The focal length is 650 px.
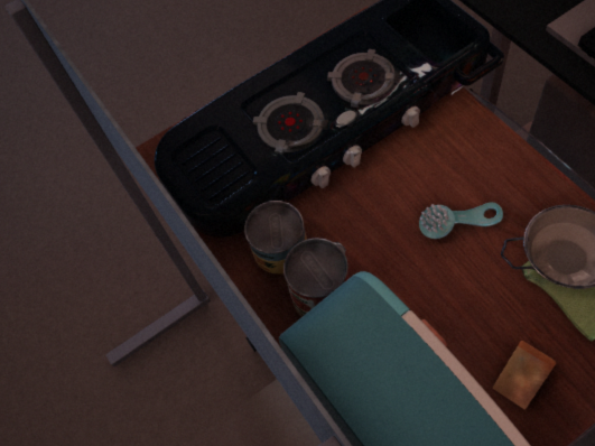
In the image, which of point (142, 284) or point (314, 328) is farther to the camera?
point (142, 284)

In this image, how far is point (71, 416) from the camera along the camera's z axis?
1436 millimetres

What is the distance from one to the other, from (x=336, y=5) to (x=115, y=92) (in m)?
0.699

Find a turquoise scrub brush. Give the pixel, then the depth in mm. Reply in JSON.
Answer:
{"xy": [444, 221], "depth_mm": 723}

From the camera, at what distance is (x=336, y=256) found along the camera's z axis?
670 millimetres

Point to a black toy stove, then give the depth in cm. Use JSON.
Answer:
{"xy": [269, 120], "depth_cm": 80.0}

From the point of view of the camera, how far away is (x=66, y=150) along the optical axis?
1.797 metres

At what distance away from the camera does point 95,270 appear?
1.605 metres

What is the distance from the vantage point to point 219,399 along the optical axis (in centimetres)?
141.6

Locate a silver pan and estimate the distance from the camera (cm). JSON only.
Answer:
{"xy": [568, 231], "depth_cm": 72.0}

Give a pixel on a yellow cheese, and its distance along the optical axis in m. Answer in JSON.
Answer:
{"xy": [524, 377], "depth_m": 0.645}

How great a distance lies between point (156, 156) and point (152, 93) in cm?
112.9

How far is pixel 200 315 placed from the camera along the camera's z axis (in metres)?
1.515

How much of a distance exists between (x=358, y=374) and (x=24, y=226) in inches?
54.75

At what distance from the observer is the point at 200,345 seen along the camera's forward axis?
4.855 ft

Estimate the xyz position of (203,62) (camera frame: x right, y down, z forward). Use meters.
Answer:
(-0.273, -0.467, 1.896)

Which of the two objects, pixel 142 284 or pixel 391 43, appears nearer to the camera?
pixel 391 43

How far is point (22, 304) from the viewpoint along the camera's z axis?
1.583m

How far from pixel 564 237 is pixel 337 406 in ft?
1.165

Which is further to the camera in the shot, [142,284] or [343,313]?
[142,284]

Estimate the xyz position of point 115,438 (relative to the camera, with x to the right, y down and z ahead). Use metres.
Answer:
(-0.389, 0.462, 1.401)
